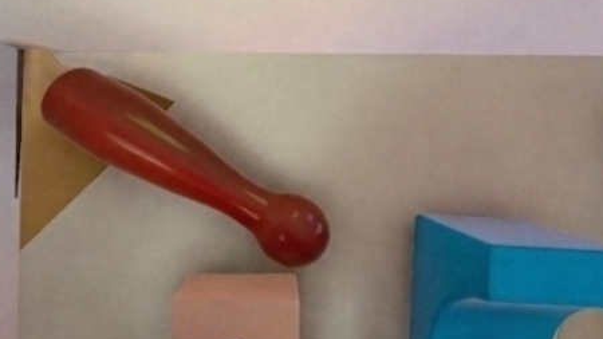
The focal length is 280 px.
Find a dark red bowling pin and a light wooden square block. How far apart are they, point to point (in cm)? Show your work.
Dark red bowling pin: at (208, 178), depth: about 6.5 cm
Light wooden square block: at (203, 322), depth: about 6.5 cm
Difference in the image plane: about 3.3 cm
Depth difference = 6.5 - 6.5 = 0.0 cm
Distance = sqrt(difference in the image plane^2 + depth difference^2) = sqrt(3.3^2 + 0.0^2) = 3.3 cm
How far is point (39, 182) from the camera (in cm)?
8.0
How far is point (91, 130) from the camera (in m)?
0.062
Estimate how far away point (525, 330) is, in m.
0.066
